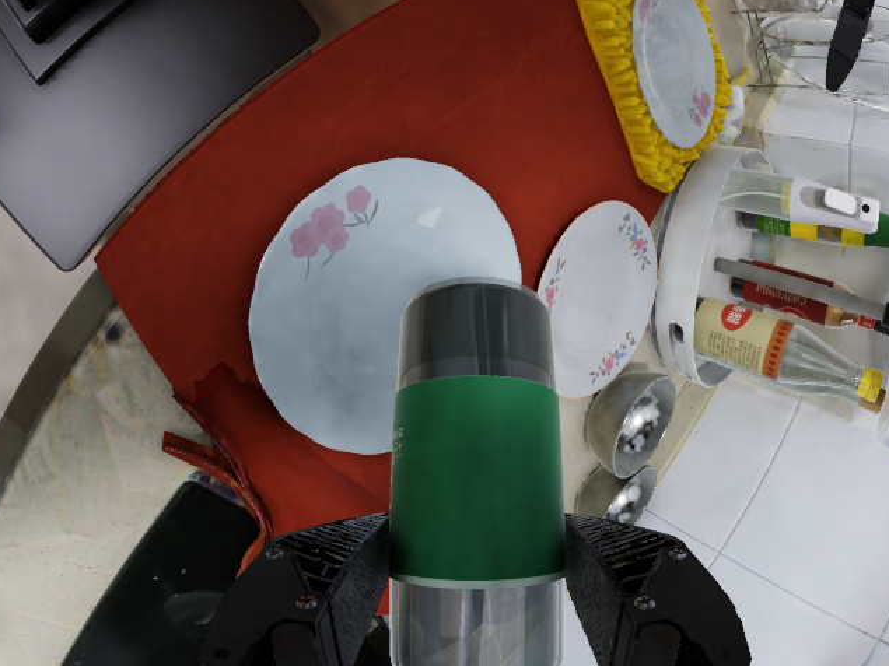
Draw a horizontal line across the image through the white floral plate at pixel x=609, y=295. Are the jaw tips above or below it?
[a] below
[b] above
[a] below
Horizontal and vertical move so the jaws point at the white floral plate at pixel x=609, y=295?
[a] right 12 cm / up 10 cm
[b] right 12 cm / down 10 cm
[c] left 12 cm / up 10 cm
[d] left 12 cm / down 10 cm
[a] right 12 cm / up 10 cm
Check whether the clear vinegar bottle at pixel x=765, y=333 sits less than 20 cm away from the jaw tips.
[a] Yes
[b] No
[b] No
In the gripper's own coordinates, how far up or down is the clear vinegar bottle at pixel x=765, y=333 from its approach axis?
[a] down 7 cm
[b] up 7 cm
[b] up 7 cm
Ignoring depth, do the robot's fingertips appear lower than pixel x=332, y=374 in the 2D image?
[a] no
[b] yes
[b] yes
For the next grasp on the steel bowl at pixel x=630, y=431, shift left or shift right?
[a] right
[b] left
[a] right
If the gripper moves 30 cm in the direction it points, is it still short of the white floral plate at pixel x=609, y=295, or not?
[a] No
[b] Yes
[a] No
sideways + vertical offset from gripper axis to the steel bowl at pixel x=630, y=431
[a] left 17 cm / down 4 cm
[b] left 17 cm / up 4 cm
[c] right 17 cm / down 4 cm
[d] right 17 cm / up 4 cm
[c] right 17 cm / down 4 cm
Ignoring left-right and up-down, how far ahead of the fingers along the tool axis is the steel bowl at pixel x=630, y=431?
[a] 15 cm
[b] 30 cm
[b] 30 cm
